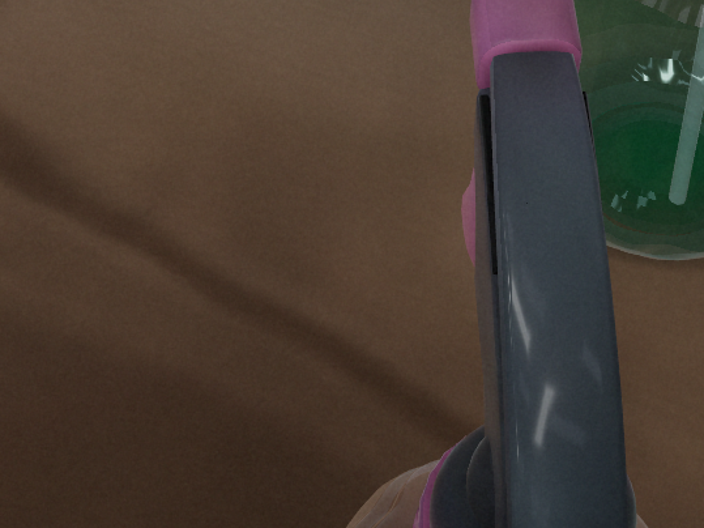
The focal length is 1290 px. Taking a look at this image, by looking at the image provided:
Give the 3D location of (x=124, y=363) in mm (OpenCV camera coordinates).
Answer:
(-62, 27, 358)

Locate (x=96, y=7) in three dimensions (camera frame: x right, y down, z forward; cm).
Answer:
(-8.7, -8.7, 43.4)

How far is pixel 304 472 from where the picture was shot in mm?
340

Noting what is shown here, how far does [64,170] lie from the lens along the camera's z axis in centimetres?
39.6

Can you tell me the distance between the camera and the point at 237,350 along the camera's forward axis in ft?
1.181

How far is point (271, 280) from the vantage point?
372 millimetres

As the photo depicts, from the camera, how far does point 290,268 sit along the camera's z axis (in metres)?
0.375

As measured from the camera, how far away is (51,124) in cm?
40.6

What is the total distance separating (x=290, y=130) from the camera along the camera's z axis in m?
0.403

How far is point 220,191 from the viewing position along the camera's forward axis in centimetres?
39.0

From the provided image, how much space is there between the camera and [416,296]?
1.210 ft

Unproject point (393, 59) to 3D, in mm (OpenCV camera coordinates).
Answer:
(14, -67, 419)
